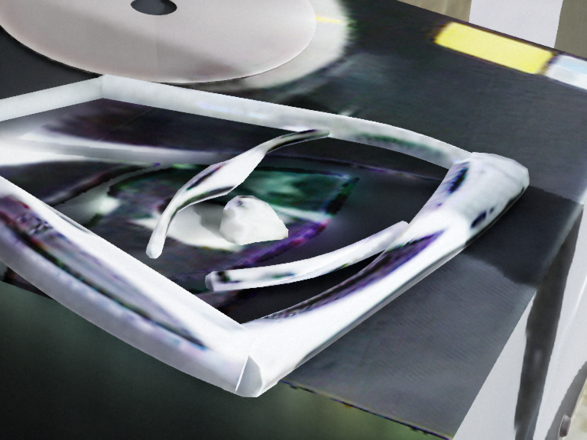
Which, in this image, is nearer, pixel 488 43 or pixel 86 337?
pixel 86 337

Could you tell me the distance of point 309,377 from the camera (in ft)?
1.724

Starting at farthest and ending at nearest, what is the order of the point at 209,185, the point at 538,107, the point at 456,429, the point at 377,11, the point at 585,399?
the point at 585,399 → the point at 377,11 → the point at 538,107 → the point at 209,185 → the point at 456,429

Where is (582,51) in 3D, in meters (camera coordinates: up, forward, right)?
(0.083, 1.069, 0.142)

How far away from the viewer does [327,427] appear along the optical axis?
0.523 metres

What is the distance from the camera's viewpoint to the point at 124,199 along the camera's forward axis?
1.933 ft

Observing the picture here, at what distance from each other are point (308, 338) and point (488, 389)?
49mm

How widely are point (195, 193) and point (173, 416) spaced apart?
0.193 feet

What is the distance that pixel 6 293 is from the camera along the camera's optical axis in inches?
21.58

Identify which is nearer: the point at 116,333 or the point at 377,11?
the point at 116,333

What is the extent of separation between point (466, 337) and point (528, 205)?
0.247ft

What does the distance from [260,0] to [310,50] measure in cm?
3.3

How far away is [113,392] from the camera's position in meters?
0.548

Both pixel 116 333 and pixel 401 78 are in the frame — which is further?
pixel 401 78

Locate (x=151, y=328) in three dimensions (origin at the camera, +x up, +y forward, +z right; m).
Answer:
(-0.026, 0.513, -0.034)

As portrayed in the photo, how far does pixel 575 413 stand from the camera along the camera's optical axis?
75.0 cm

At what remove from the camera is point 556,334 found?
25.01 inches

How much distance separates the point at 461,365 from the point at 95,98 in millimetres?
132

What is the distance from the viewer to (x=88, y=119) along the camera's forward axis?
0.626m

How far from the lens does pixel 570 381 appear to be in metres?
0.708

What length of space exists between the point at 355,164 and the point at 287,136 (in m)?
0.036

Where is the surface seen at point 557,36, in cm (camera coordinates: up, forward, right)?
(9.5, 112.3, 13.7)

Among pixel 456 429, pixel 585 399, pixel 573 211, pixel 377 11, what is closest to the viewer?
pixel 456 429
